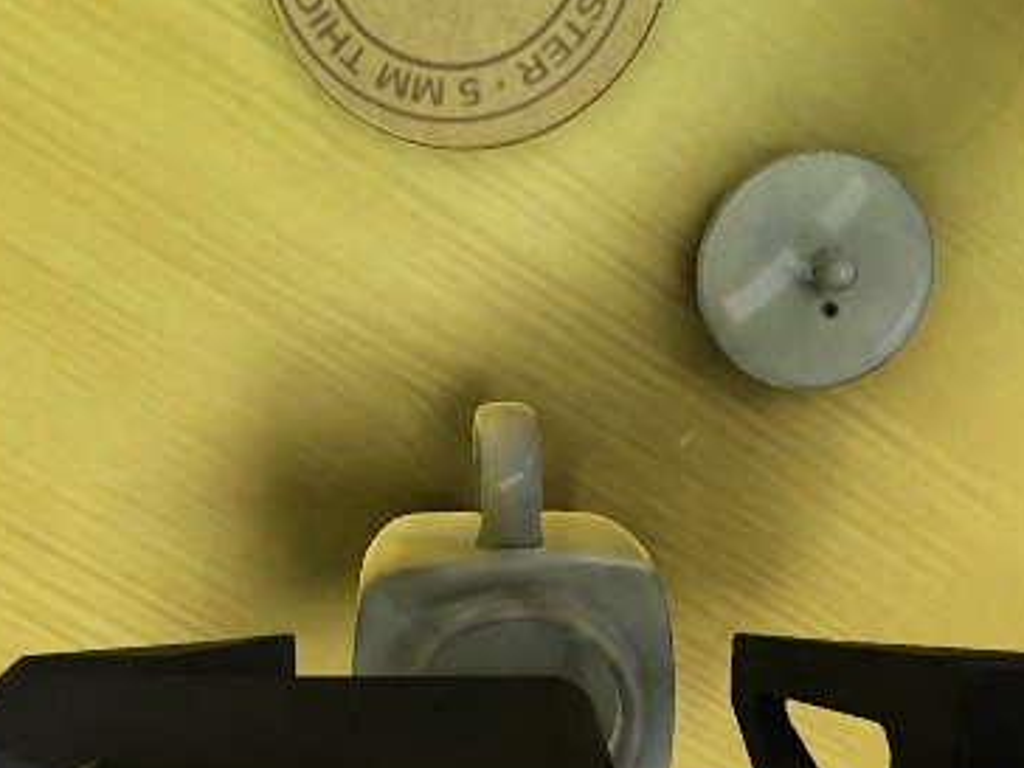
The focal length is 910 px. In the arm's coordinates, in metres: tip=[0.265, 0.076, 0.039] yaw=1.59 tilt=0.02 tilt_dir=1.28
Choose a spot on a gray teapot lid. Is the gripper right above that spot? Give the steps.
Gray teapot lid: at (780, 302)
Going straight down, the gripper lands at: (498, 579)
Error right in the picture ~ 0.063 m
Error up in the picture ~ 0.070 m
Picture right, in the arm's axes = (cos(yaw), sin(yaw)) = (cos(1.59), sin(1.59)) = (-0.019, 1.000)
Picture up, in the arm's axes = (-sin(yaw), cos(yaw)) = (-1.000, -0.019)
Move = error right * picture right + error up * picture up = 0.063 * (-0.019, 1.000) + 0.070 * (-1.000, -0.019) = (-0.071, 0.062) m
Target = tip + move = (0.265, 0.076) + (-0.071, 0.062) = (0.194, 0.138) m
Distance to move = sqrt((-0.071)**2 + 0.062**2) = 0.094 m
Lined up (within 0.02 m)? 0.094 >= 0.02, so no
